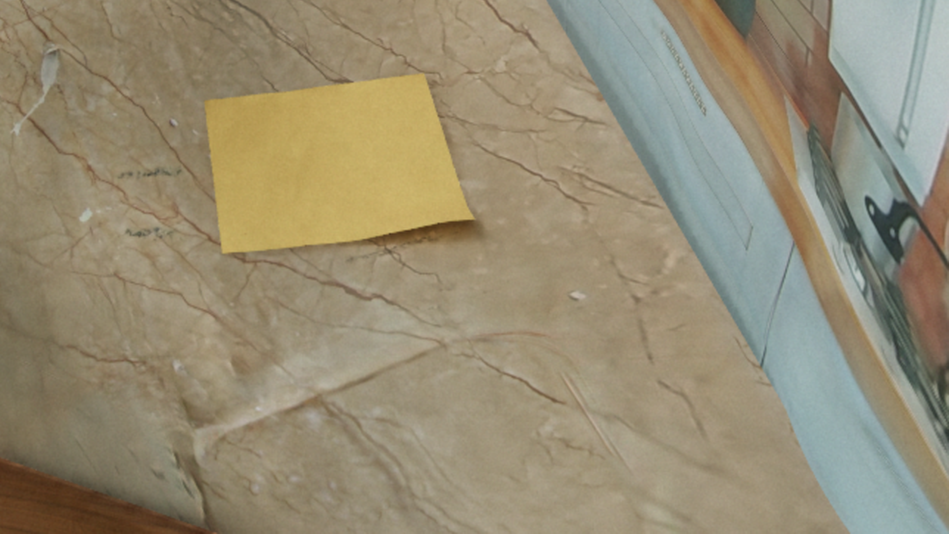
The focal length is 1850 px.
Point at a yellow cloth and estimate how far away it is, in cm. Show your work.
Pixel: (316, 199)
Edge pixels: (213, 178), (447, 149)
Size in the image = √((447 - 213)² + (178 - 149)²) = 236 px
True size ≈ 16.9 cm
Depth = focal length · true size / size in the image = 1850 · 16.9 / 236 = 132.5 cm
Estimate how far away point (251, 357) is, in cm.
122.9
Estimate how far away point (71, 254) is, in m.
1.288
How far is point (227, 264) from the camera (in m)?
1.279
